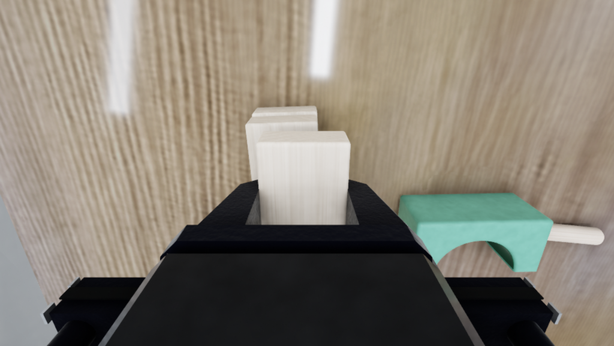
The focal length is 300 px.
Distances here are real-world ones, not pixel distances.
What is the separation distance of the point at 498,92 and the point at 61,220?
0.23 meters

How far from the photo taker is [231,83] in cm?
13.3

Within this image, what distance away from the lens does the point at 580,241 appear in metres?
0.15

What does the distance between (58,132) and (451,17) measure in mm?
186

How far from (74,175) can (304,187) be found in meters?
0.13

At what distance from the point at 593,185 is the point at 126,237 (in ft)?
0.82

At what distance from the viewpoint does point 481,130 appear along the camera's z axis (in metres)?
0.14

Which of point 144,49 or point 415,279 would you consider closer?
point 415,279

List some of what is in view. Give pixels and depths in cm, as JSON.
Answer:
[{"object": "natural rectangle block", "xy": [265, 112], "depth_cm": 12.5}, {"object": "thin wooden peg", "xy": [583, 235], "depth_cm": 15.4}, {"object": "green arch block", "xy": [471, 214], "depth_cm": 13.4}]

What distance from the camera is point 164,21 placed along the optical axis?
124 mm

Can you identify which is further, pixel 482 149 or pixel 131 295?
pixel 482 149

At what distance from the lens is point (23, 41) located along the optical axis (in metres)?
0.13

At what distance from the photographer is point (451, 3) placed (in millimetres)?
121

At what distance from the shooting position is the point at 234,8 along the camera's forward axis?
0.12 m

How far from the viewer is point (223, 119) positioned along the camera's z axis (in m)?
0.14

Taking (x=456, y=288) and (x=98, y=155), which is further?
(x=98, y=155)

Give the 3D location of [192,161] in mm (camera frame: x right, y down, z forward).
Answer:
(-57, -6, 148)

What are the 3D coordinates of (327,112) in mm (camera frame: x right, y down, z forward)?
(9, -28, 138)
